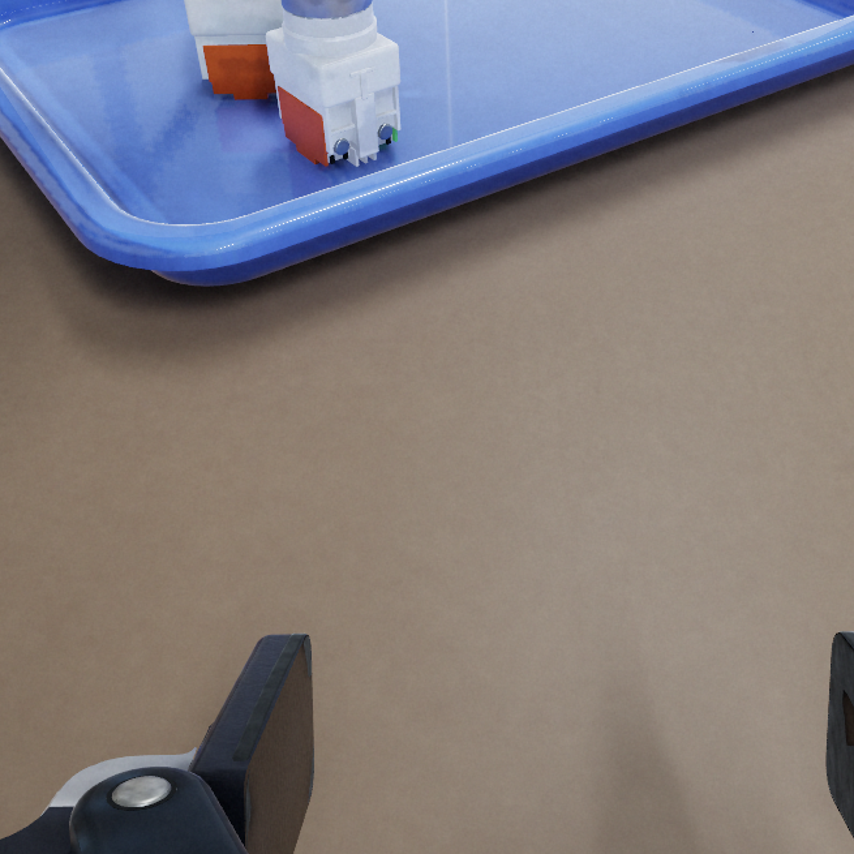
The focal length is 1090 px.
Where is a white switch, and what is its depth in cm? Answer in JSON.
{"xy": [347, 76], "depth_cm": 33.1}
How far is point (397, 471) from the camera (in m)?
0.25
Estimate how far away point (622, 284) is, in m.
0.31
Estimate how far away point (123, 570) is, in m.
0.23
